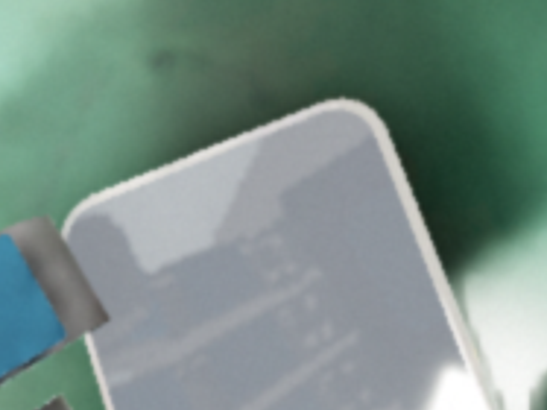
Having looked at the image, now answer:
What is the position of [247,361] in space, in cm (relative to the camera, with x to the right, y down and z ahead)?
(-0.2, 3.1, 12.3)

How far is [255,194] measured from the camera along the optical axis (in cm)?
12.2

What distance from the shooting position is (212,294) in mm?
125

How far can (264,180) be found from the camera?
0.12m

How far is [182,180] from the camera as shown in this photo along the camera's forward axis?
0.416 feet

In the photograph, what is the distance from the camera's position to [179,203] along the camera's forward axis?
0.13 metres

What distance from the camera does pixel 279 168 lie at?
0.395ft

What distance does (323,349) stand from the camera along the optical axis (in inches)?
4.66

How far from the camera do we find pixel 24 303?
0.377 feet

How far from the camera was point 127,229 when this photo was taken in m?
0.13
